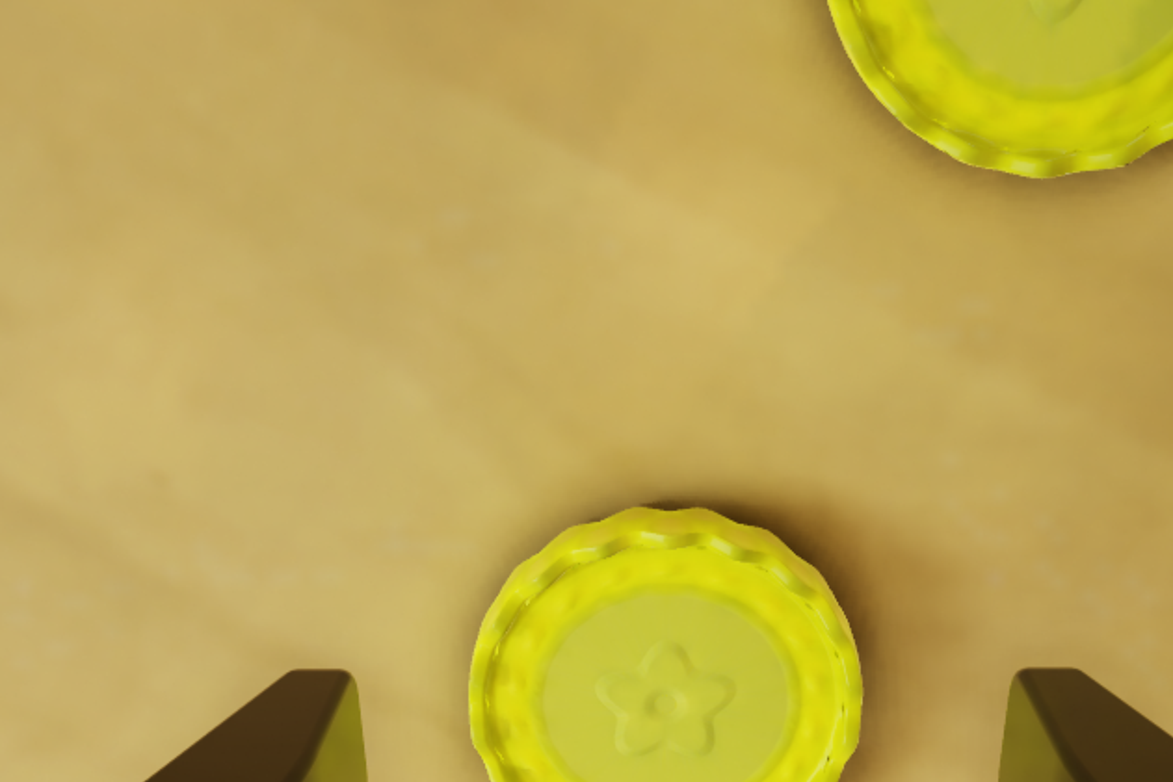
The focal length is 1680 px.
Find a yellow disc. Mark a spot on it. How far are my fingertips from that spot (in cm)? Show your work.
Where the fingertips would meet: at (683, 738), depth ≈ 11.1 cm
Yellow disc: at (621, 716), depth ≈ 13.7 cm
Ahead = object depth - fingertip depth = 13.7 - 11.1 = 2.6 cm
Right of the fingertips ≈ -0.5 cm
Down from the fingertips ≈ 0.0 cm
Distance = √(ahead² + right² + down²) = √(2.6² + (-0.5)² + 0.0²) = 2.6 cm
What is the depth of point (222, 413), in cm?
13.0
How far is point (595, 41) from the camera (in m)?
0.117
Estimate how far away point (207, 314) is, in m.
0.126
